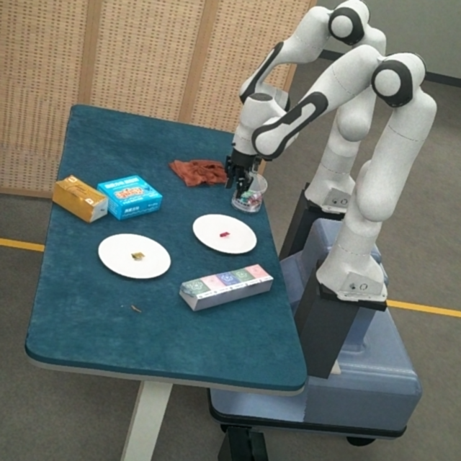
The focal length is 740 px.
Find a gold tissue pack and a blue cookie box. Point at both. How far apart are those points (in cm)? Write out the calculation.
Gold tissue pack: at (91, 201), depth ~ 218.9 cm
Blue cookie box: at (124, 200), depth ~ 226.7 cm
Difference in the image plane ~ 8.8 cm
Depth difference = 226.7 - 218.9 = 7.8 cm
Straight-line distance = sqrt(difference in the image plane**2 + depth difference**2) = sqrt(8.8**2 + 7.8**2) = 11.8 cm
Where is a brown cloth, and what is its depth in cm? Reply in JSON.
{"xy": [202, 171], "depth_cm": 261.8}
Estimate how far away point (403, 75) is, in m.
1.843
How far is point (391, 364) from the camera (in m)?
2.587
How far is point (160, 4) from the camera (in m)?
3.084
